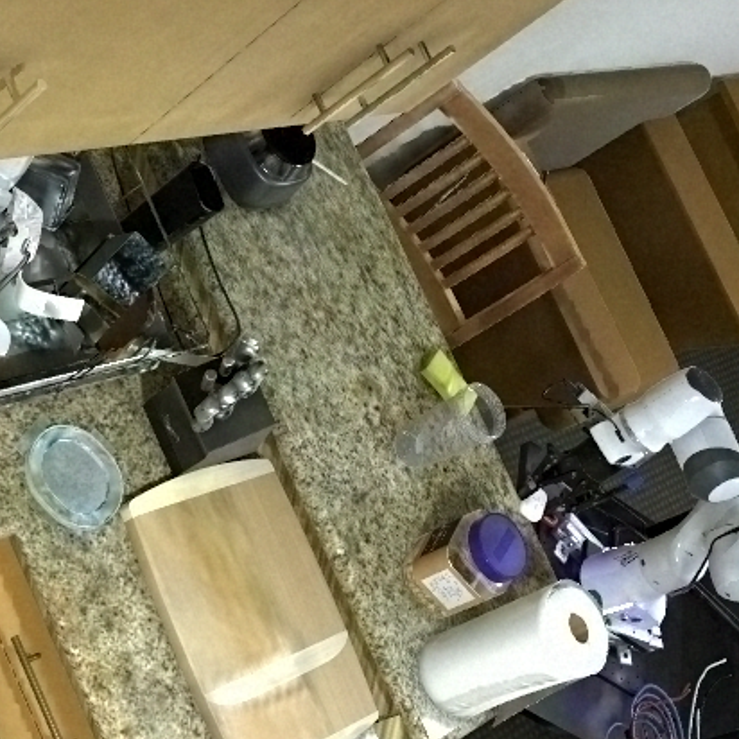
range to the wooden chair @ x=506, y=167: 3.25 m
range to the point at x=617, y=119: 4.22 m
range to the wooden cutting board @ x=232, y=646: 2.45 m
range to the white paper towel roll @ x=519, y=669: 2.44 m
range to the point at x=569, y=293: 3.80 m
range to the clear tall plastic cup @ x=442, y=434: 2.66 m
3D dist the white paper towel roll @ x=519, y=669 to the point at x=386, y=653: 0.23 m
